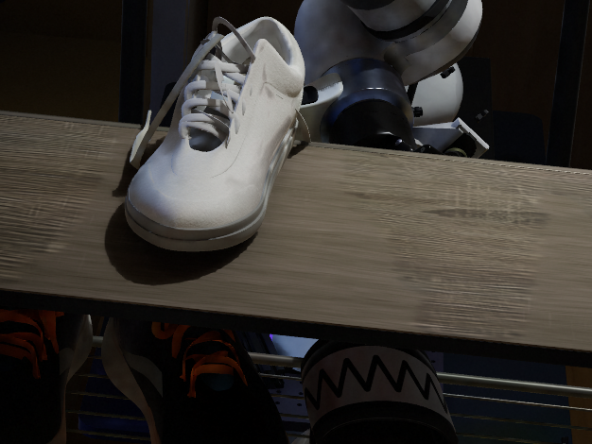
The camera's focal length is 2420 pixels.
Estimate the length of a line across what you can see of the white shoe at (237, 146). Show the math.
Actual span ≈ 11.3 cm
Edge pixels: (164, 102), (279, 171)
Span in the image = √((279 - 164)² + (171 - 102)²) = 134 px
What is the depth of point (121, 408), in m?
2.770
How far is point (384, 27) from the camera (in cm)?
220.4
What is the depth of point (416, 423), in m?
2.038
